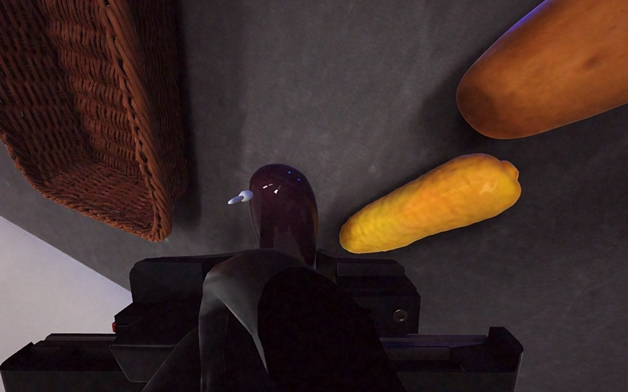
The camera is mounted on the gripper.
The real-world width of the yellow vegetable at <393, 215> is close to 4.2 cm.
